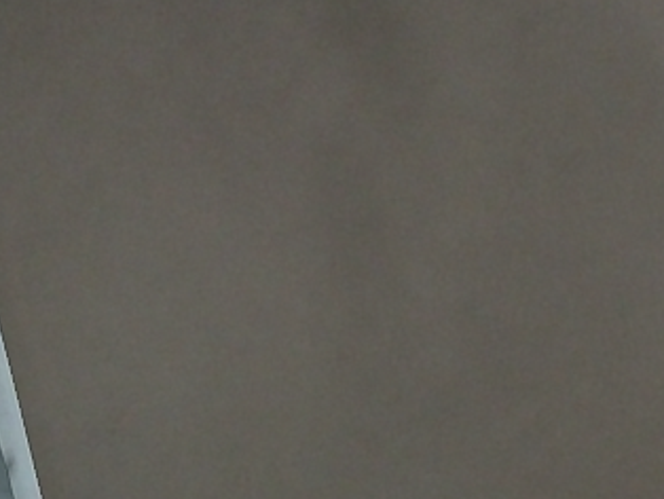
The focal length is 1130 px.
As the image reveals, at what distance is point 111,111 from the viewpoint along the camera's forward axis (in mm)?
389

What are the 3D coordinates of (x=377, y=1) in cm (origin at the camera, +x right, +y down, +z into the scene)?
(1.5, -8.4, 37.5)

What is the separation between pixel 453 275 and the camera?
34.7cm

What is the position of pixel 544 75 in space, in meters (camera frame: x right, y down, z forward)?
(0.067, -0.055, 0.355)

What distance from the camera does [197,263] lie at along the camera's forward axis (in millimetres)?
368

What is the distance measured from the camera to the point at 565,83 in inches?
13.89

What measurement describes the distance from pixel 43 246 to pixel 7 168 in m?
0.033

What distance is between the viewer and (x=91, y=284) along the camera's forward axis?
0.375m

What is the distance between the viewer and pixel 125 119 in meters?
0.387

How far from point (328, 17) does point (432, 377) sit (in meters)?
0.126

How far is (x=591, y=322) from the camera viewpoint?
0.334m

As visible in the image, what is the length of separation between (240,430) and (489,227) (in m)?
0.099

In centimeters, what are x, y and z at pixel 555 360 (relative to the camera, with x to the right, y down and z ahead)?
(6.6, 3.2, 33.4)

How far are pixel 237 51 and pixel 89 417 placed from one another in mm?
130

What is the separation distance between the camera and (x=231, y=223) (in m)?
0.368

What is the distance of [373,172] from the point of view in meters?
0.361
